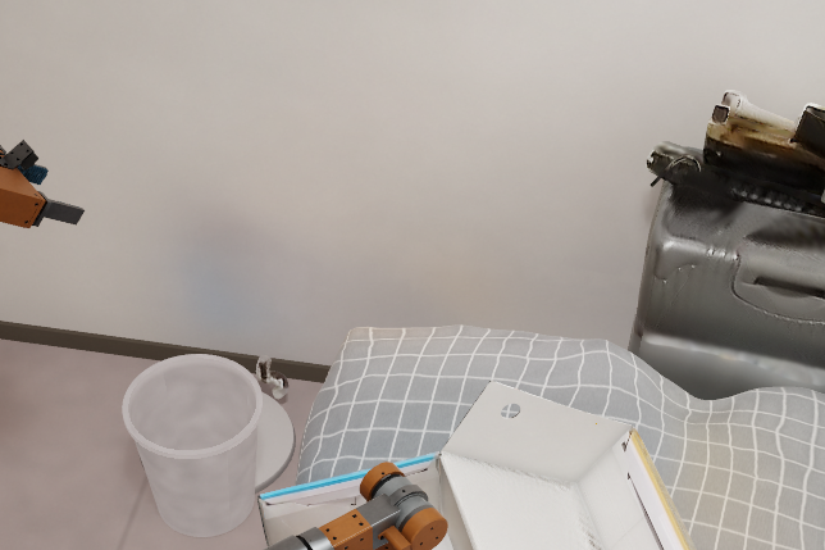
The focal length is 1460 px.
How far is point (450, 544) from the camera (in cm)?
186.2
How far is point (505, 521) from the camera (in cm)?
178.5
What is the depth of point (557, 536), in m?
1.83
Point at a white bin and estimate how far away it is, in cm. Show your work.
Position in the image: (200, 405)
Edges: (192, 353), (192, 535)
Apparent span = 535 − 353 = 182 px
Real span ≈ 31.4 cm
Depth = focal length × real span ÷ apparent span = 1460 × 31.4 ÷ 182 = 251.9 cm
